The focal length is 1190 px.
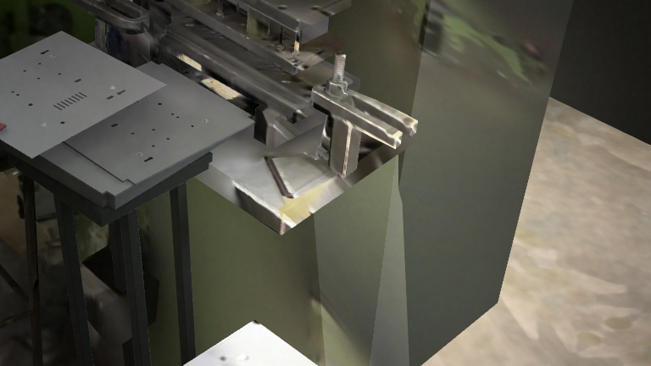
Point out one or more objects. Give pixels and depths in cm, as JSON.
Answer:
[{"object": "grey metal plate", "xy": [81, 91], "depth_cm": 194.5}, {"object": "metal clamp", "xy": [381, 117], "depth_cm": 193.5}]

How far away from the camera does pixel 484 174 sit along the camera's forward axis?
8.200ft

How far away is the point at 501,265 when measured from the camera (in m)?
2.83

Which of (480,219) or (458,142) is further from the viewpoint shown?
(480,219)

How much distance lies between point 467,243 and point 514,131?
10.67 inches

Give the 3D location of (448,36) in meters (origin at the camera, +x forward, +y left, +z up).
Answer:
(2.092, -0.216, 0.256)

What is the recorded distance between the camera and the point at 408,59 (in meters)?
2.07

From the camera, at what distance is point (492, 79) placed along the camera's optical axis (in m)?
2.31

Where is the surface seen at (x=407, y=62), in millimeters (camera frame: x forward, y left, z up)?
(2076, -142, 210)

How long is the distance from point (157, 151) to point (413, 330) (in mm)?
903

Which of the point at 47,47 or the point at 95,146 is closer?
the point at 95,146

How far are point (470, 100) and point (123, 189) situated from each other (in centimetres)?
75.6

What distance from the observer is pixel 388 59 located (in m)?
2.10

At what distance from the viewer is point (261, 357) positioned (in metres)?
1.60

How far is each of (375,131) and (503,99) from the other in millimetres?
582

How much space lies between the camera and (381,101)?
215.6cm

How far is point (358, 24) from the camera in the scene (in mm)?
2119

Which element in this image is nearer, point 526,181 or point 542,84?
point 542,84
